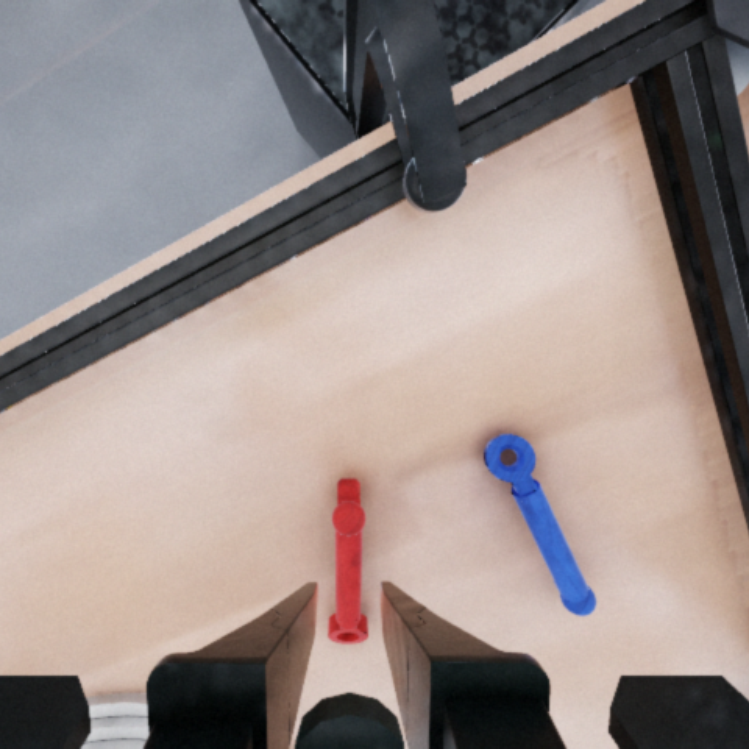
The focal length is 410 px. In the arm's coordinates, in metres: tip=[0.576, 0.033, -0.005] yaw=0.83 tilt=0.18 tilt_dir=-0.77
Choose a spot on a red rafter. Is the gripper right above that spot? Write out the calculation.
Red rafter: at (347, 515)
Spot straight below the gripper: (348, 551)
Offset right in the image ≈ -0.001 m
Offset up in the image ≈ 0.020 m
Image right, in the arm's axes = (cos(yaw), sin(yaw)) = (cos(0.83), sin(0.83)) = (0.675, 0.738)
Image up, in the arm's axes = (-sin(yaw), cos(yaw)) = (-0.738, 0.675)
Move = offset right × image right + offset up × image up = -0.001 × (0.675, 0.738) + 0.020 × (-0.738, 0.675) = (-0.015, 0.013) m
Target = tip + move = (0.576, 0.033) + (-0.015, 0.013) = (0.561, 0.046) m
Distance to move = √((-0.015)² + 0.013²) = 0.01985 m
Lined up (within 0.02 m)? 0.01985 < 0.02, so yes
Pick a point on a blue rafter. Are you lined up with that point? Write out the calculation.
Blue rafter: at (582, 599)
Spot straight below the gripper: (348, 551)
Offset right in the image ≈ 0.113 m
Offset up in the image ≈ -0.028 m
Image right, in the arm's axes = (cos(yaw), sin(yaw)) = (cos(0.83), sin(0.83)) = (0.675, 0.738)
Image up, in the arm's axes = (-sin(yaw), cos(yaw)) = (-0.738, 0.675)
Move = offset right × image right + offset up × image up = 0.113 × (0.675, 0.738) + (-0.028) × (-0.738, 0.675) = (0.097, 0.064) m
Target = tip + move = (0.576, 0.033) + (0.097, 0.064) = (0.673, 0.097) m
Distance to move = √(0.097² + 0.064²) = 0.116 m
Lined up (within 0.02 m)? 0.116 ≥ 0.02, so no
